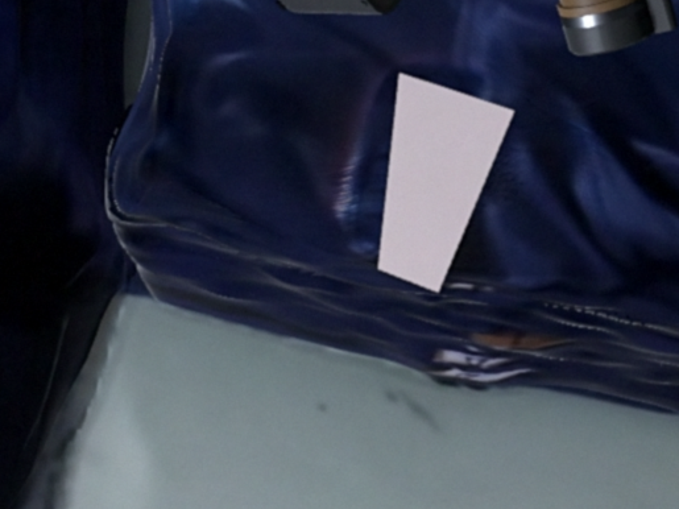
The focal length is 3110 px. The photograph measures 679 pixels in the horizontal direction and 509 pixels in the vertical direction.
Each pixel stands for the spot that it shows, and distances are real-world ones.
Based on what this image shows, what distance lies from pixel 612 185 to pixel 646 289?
0.067 meters

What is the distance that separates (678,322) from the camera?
1907mm

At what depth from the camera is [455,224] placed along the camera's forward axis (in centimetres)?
189.2

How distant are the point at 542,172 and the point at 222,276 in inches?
9.18

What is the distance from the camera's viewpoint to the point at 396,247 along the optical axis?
1888mm

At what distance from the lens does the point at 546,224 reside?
6.224 feet

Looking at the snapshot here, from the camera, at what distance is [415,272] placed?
1.885 metres

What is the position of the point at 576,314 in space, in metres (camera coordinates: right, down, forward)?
(0.148, 0.038, 1.943)

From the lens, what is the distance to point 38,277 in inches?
79.36

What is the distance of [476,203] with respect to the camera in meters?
1.901

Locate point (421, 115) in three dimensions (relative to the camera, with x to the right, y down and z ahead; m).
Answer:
(0.050, -0.085, 1.910)

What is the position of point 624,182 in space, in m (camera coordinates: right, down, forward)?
(0.174, -0.044, 1.903)

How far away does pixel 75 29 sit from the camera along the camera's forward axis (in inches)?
80.18

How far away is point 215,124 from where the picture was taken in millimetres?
1893
